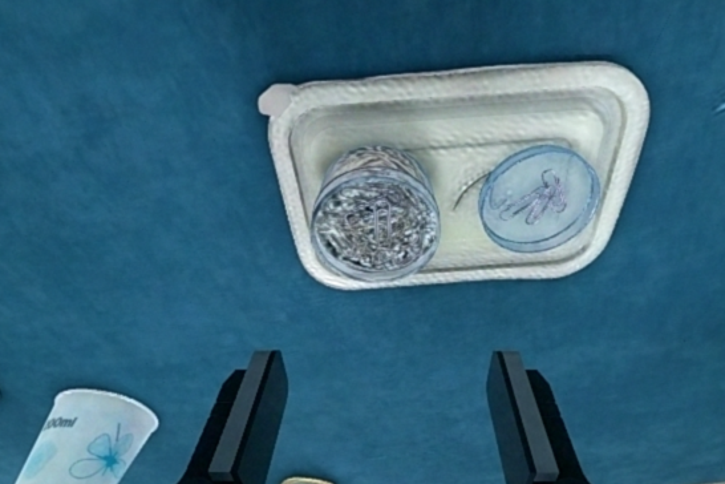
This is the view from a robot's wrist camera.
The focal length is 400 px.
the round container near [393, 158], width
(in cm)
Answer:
5.6
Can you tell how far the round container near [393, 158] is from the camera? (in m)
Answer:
0.183
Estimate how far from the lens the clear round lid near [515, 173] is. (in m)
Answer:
0.205
